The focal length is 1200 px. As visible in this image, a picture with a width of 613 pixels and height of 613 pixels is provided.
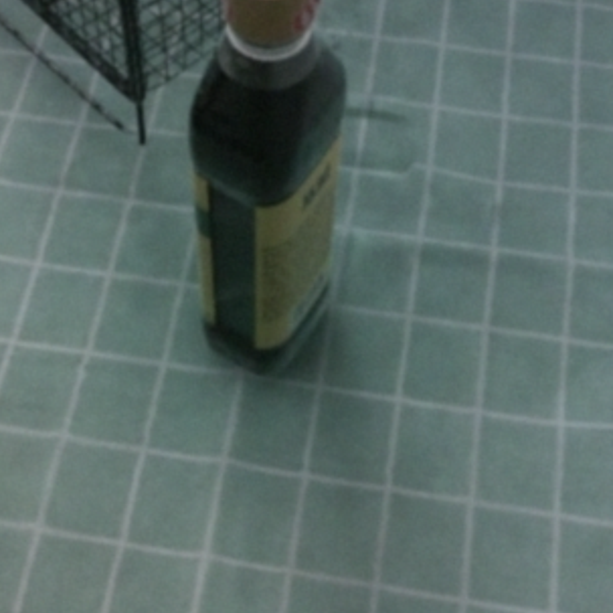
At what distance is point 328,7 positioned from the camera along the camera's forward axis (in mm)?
725

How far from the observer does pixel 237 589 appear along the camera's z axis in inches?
21.40

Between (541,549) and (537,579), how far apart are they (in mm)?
14

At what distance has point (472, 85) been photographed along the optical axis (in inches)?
27.52

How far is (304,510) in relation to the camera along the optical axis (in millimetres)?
563

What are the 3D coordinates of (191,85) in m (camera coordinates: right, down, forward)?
(-0.067, -0.128, 0.692)

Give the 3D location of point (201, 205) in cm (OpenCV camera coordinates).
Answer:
(-4.3, -4.2, 49.3)

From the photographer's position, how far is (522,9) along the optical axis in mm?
731

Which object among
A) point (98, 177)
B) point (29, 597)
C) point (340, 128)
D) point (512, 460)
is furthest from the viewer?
point (98, 177)

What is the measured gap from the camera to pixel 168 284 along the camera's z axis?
0.624 m

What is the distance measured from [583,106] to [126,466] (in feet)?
1.090

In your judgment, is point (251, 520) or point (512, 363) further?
point (512, 363)

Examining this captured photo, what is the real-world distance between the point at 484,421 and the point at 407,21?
0.865 feet

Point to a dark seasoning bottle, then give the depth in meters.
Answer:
(276,85), 0.432 meters

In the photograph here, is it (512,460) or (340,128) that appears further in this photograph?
(512,460)

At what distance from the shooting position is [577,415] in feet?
1.941

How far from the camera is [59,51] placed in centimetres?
70.3

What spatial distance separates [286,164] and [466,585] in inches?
8.58
